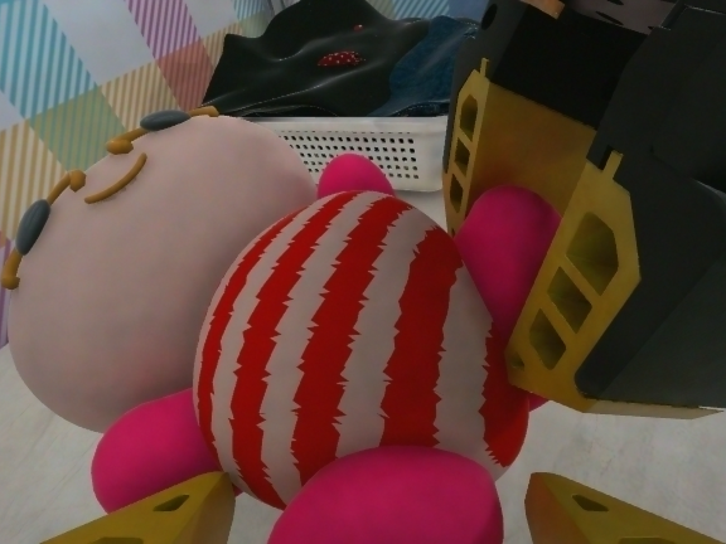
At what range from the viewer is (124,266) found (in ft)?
0.379

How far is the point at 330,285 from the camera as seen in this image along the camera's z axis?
8.8cm

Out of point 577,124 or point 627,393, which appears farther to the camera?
point 577,124

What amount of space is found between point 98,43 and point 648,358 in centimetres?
59.0

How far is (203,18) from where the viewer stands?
56.3 centimetres

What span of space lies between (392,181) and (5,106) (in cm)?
39.3

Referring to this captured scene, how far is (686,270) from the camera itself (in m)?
0.044

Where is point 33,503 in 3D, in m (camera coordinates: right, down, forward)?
(-0.230, 0.163, 0.284)

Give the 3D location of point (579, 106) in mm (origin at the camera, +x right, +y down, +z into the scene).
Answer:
(55, -42, 95)

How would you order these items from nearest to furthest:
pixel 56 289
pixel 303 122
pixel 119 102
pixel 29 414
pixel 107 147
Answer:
pixel 56 289 < pixel 107 147 < pixel 29 414 < pixel 303 122 < pixel 119 102

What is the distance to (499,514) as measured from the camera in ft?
0.275

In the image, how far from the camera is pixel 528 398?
104mm

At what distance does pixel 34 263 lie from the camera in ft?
0.407

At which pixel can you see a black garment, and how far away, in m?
(295, 51), 0.507 m

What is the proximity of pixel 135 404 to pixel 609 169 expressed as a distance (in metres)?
0.136

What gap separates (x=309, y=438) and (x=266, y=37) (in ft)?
1.822

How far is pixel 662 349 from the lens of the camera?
0.173 ft

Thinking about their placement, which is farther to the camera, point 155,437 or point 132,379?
point 132,379
